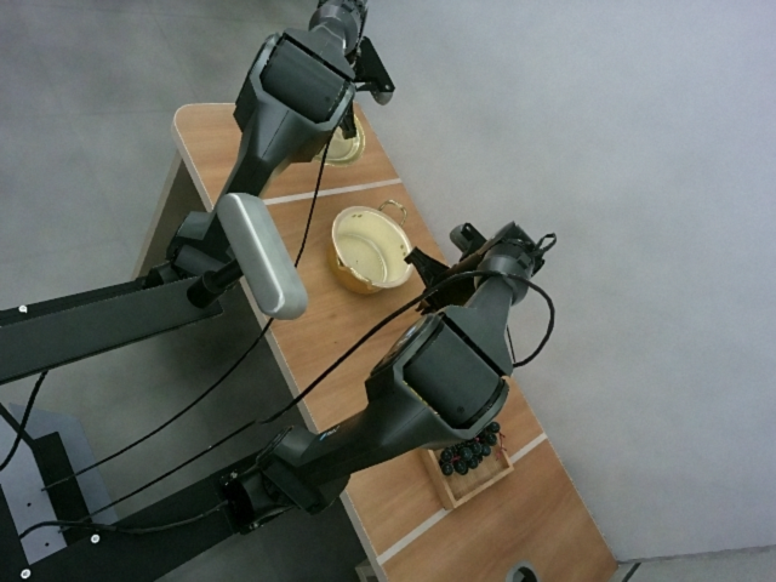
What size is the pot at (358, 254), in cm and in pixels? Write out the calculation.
True span ≈ 16.0 cm
Edges: (362, 206), (374, 292)
Span in pixels = √((374 - 362)² + (292 - 206)²) = 87 px
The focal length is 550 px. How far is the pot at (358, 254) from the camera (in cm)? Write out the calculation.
Distance from the camera = focal length × true span / span in pixels = 550 × 16.0 / 87 = 101.1 cm
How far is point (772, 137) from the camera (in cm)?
69.1
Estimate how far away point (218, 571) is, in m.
1.334
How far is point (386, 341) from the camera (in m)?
0.974
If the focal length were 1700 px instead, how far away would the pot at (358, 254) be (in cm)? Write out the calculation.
Distance from the camera = focal length × true span / span in pixels = 1700 × 16.0 / 87 = 312.6 cm
